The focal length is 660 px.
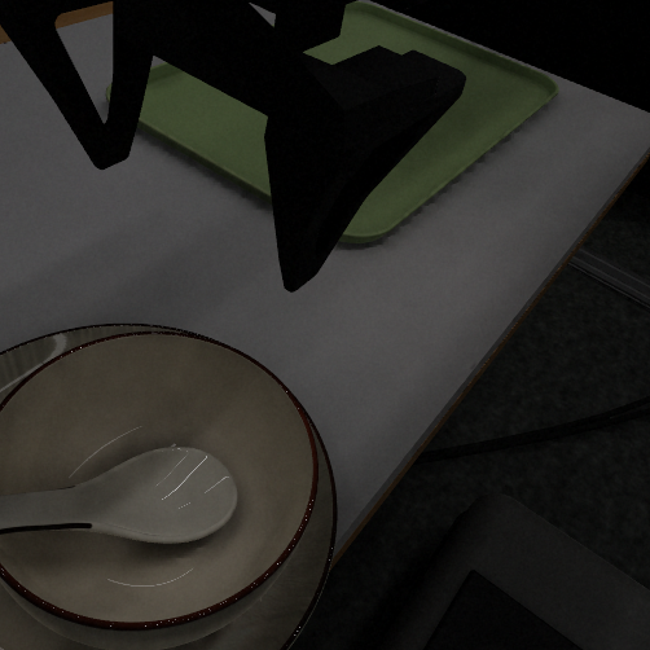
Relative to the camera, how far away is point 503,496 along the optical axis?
32.87 inches

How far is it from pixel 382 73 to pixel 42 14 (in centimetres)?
10.9

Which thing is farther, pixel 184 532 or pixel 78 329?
pixel 78 329

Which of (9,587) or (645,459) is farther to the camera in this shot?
(645,459)

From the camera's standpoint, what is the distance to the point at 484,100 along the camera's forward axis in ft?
2.06

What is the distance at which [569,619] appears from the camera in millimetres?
732

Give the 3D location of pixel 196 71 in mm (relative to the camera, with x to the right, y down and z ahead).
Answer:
(-30, -59, 152)

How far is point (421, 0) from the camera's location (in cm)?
17.2

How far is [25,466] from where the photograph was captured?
0.25 metres

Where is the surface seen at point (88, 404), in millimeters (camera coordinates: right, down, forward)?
(-97, 33, 269)

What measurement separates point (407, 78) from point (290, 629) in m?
0.19

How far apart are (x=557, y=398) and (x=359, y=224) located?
88.0cm

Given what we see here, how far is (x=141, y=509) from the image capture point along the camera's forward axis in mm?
259

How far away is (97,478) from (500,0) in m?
1.58

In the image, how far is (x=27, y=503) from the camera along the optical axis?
21.1cm

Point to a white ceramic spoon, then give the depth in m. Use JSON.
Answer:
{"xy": [159, 503], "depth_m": 0.266}

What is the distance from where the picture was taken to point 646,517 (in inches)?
42.03

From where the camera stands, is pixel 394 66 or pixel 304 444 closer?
pixel 394 66
